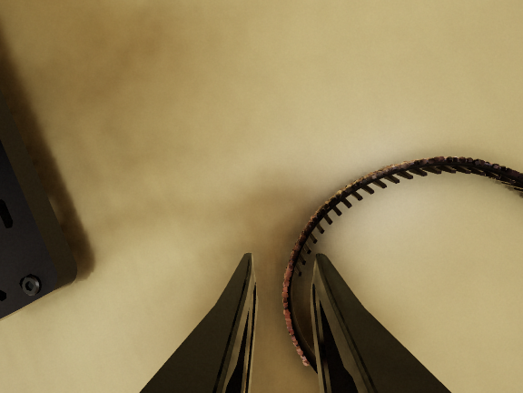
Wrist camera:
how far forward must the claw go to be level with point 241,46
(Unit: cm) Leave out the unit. 7.8
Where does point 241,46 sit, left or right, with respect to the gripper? left
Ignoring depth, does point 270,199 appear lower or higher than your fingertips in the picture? Higher
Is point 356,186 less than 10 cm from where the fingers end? Yes
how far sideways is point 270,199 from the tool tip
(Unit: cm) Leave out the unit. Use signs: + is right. -0.6
